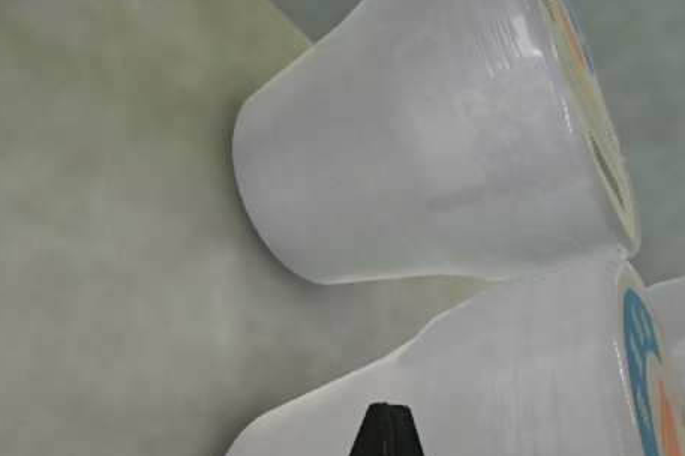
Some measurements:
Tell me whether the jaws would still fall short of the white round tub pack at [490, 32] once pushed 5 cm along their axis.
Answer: yes
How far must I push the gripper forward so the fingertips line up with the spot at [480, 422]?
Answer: ~0.017 m
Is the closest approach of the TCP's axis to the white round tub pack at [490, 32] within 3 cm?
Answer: no
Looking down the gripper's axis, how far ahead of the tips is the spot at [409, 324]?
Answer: ~0.189 m
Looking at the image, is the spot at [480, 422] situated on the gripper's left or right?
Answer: right
